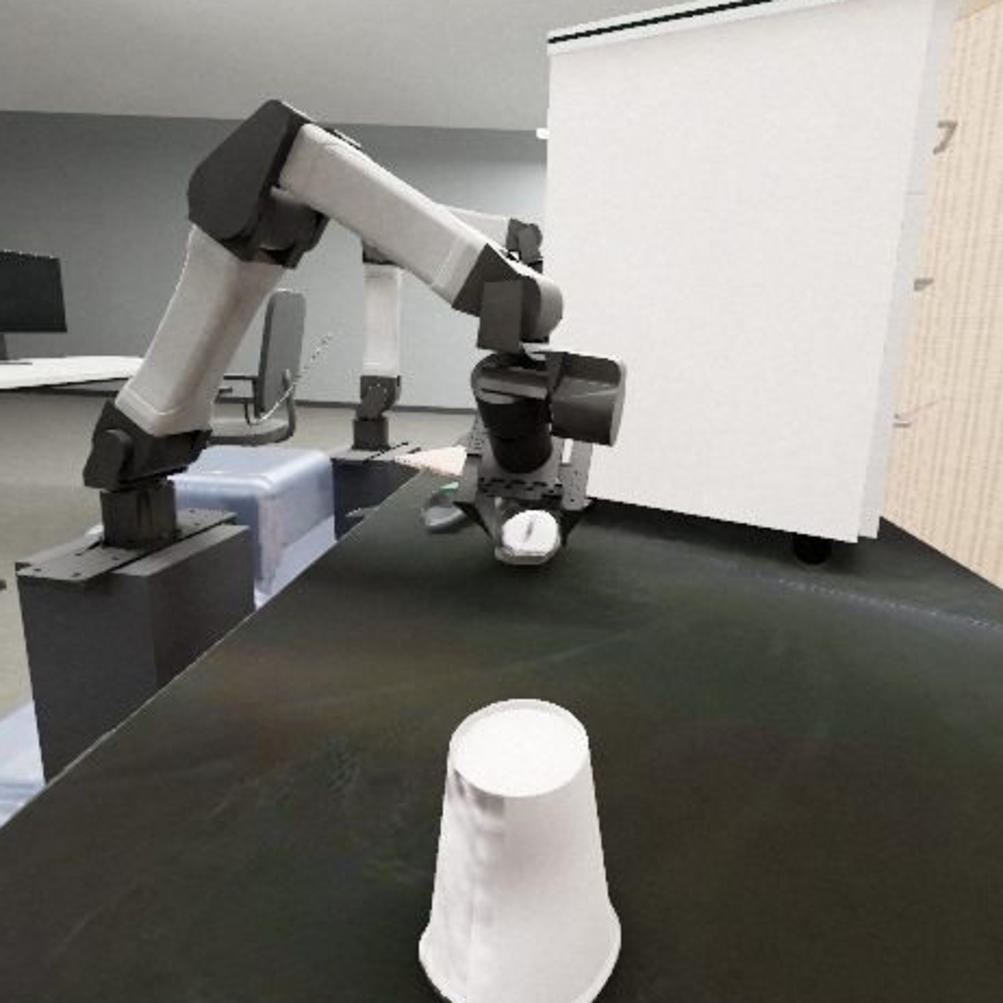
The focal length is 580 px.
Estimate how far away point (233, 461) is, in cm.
83.1
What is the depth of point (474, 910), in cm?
19.8
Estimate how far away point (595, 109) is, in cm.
63.7
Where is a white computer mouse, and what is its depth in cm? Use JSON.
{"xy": [522, 535], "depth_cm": 59.3}
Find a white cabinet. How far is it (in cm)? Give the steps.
Pixel: (752, 359)
Opposite edges: (545, 221), (918, 257)
Span in the image = √((918 - 545)² + (257 - 221)²) = 375 px
Actual span ≈ 38.9 cm
Distance = focal length × actual span / span in the image = 580 × 38.9 / 375 = 60.2 cm
